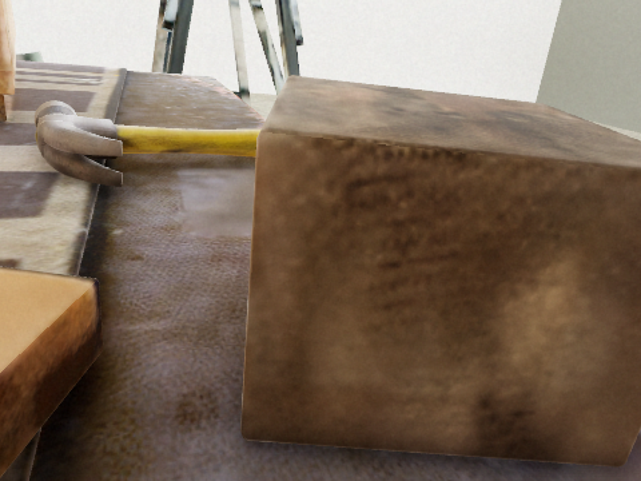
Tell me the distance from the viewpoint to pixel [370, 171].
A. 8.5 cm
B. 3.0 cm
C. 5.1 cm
A
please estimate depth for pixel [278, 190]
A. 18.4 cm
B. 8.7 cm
B
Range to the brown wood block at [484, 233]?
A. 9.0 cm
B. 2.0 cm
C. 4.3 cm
A
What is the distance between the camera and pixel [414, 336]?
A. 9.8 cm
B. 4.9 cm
A
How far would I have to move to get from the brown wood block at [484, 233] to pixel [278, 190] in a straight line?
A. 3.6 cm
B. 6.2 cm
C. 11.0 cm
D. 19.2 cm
A
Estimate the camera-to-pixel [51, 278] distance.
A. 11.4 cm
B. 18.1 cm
A
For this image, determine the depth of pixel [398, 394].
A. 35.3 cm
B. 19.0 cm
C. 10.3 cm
C
